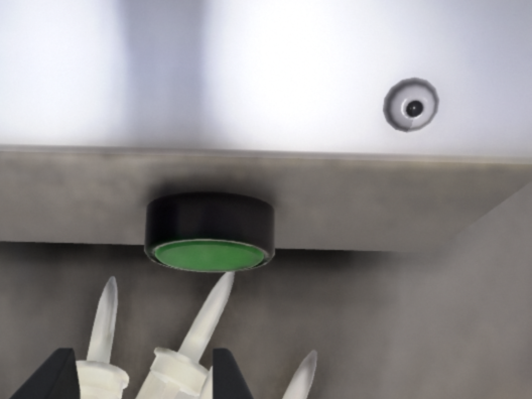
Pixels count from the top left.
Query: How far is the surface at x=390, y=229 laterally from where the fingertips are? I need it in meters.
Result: Looks like 0.06 m right.
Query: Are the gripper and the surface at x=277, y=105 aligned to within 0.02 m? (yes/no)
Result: no
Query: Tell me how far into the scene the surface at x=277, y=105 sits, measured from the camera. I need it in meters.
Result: Its depth is about 0.12 m.
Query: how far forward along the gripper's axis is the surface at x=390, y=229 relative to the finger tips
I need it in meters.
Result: Estimated 0.04 m.
